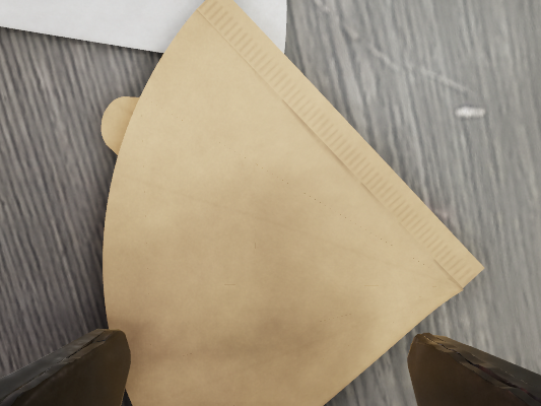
How far is the brown coffee filter near (x=209, y=287) from where the picture was taken? Give it in cm. Roughly is fine. Use a full sentence.
Answer: The brown coffee filter near (x=209, y=287) is at a depth of 14 cm.
Could you check which is nearer to the camera, pixel (x=165, y=88) or pixel (x=98, y=380)? Use a full sentence.
Answer: Of the two, pixel (x=165, y=88) and pixel (x=98, y=380), the one nearest the camera is pixel (x=98, y=380).
What's the distance to pixel (x=448, y=297) from the camera position? Give it in cm. Roughly is fine. Use a full sentence.
Answer: The camera sees pixel (x=448, y=297) at a depth of 15 cm.
So how far away from us is pixel (x=118, y=251) in this picture? Give it in cm. Roughly is fine. Use a full sentence.
Answer: The image puts pixel (x=118, y=251) at a depth of 14 cm.
Pixel (x=373, y=336) — depth? Give it in cm. Roughly is fine. Use a full sentence.
Answer: Along the camera's viewing axis, pixel (x=373, y=336) is 15 cm out.
For this image, determine the depth of pixel (x=6, y=195). Give it in cm. Roughly is fine. Use a full sentence.
Answer: In camera coordinates, pixel (x=6, y=195) has a depth of 14 cm.
Determine whether pixel (x=79, y=47) is located at a distance greater than 7 cm from the camera. Reply YES or NO.
Answer: YES.
